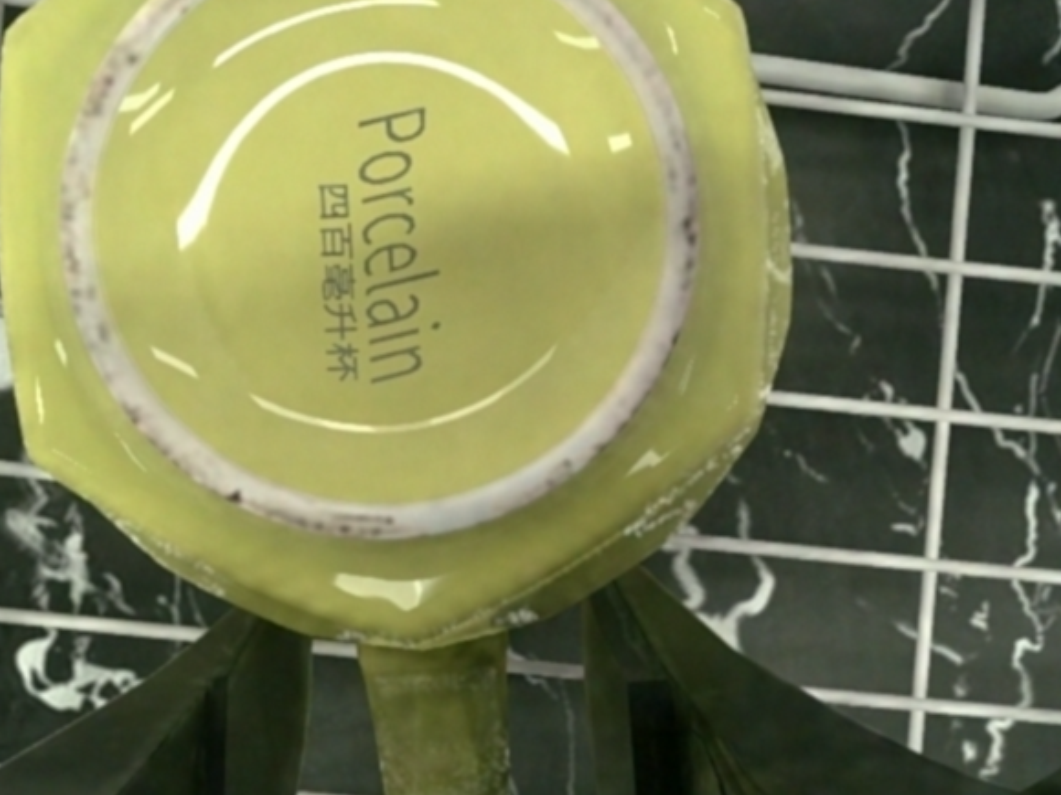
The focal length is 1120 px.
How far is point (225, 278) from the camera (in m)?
0.084
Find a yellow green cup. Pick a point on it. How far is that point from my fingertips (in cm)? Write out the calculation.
Where the fingertips would meet: at (458, 545), depth ≈ 14.1 cm
Yellow green cup: at (366, 92), depth ≈ 8.4 cm
Forward = object depth − fingertip depth = 8.4 − 14.1 = -5.7 cm
Right of the fingertips ≈ -0.3 cm
Down from the fingertips ≈ -4.3 cm
Total distance = √(forward² + right² + down²) = √((-5.7)² + (-0.3)² + (-4.3)²) = 7.1 cm
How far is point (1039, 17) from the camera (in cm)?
24.5
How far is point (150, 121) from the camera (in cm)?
8.1
